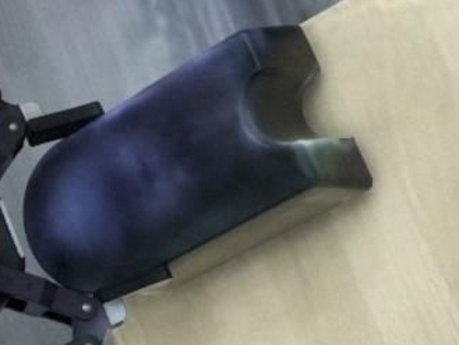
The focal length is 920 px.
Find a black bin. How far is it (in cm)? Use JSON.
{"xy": [184, 176], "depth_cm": 44.0}
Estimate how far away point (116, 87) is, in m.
1.517
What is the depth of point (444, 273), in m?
0.451
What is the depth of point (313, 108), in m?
0.476
